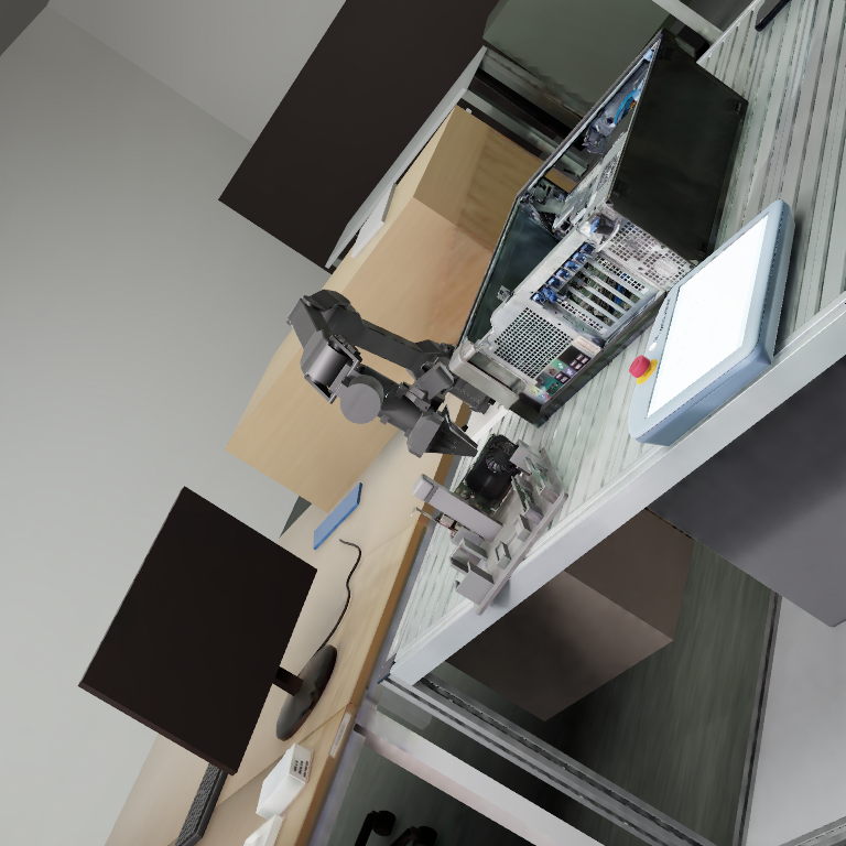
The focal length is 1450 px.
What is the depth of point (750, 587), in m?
3.21
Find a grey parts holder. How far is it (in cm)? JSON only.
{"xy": [506, 543], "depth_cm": 203.5}
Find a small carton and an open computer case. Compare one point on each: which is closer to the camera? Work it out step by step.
Small carton: pixel (279, 784), depth ≈ 254.8 cm
Open computer case: pixel (636, 213), depth ≈ 193.2 cm
Depths: 193.2 < 254.8
Closer to the camera: open computer case
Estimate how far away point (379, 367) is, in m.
3.50
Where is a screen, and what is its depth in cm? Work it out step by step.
Position in the image: (210, 598)
Opposite edges: (130, 585), (320, 696)
Span in the image = √((320 − 130)² + (696 − 585)²) = 220 px
True span ≈ 42.2 cm
Distance from the camera = focal length × true span ÷ span in the image = 1450 × 42.2 ÷ 220 = 278.1 cm
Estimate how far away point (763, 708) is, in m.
2.58
